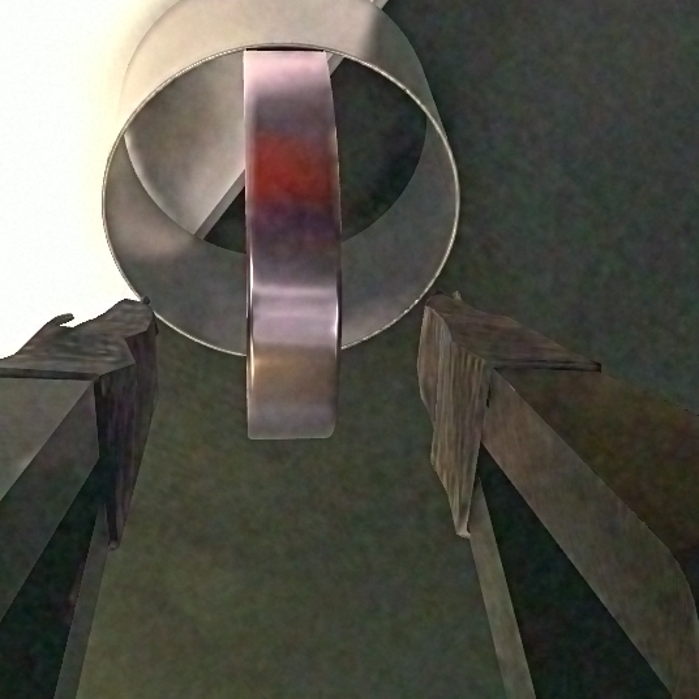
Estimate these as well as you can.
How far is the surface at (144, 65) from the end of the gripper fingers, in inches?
The surface at (144, 65) is 2.2in away.

